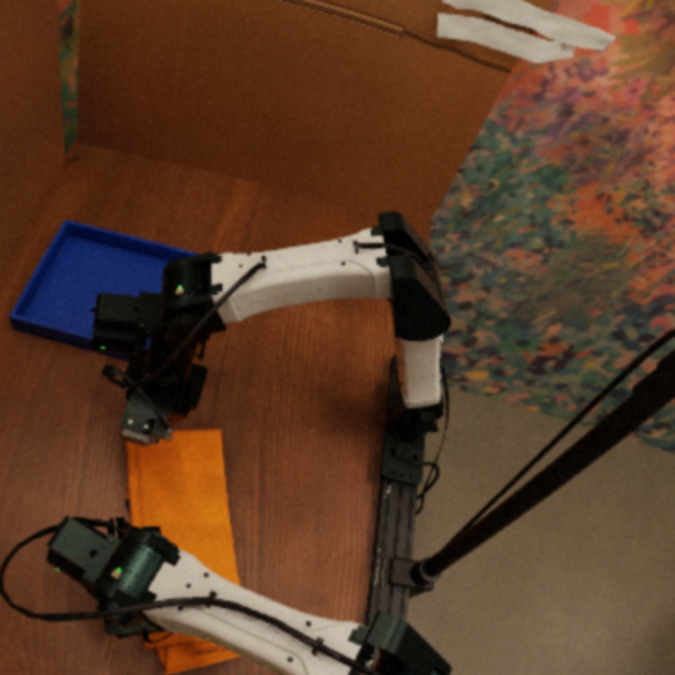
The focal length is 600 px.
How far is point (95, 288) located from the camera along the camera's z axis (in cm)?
100.6

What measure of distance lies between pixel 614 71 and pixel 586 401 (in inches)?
49.84

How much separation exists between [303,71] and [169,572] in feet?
3.012

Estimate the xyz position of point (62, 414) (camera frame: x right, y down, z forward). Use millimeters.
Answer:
(-429, 109, 868)

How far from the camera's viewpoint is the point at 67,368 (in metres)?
0.913

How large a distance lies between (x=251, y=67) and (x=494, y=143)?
20.84 inches

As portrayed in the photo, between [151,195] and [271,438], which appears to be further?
[151,195]

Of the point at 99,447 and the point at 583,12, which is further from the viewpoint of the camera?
the point at 583,12

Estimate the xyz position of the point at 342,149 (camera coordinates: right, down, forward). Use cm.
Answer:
(1.2, -38.0, 117.7)

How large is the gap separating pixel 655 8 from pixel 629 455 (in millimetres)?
1715

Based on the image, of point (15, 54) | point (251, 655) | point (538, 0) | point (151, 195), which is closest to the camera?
point (251, 655)

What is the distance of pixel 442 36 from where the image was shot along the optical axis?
959 millimetres

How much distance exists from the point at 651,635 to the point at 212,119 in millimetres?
2079

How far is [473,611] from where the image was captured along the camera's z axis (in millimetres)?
1624

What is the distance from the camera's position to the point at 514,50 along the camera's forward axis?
95.7cm

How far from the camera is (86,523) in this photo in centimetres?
54.6

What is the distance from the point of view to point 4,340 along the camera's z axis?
90.8 cm

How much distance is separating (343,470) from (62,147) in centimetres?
85.7

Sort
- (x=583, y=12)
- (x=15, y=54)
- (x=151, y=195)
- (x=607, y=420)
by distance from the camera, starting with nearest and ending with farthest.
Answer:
(x=607, y=420)
(x=15, y=54)
(x=583, y=12)
(x=151, y=195)

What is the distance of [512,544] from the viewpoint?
178.4 centimetres

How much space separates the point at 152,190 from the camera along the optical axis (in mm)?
1178

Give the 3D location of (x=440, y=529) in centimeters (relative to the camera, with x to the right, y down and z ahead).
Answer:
(31.8, 57.4, 174.3)
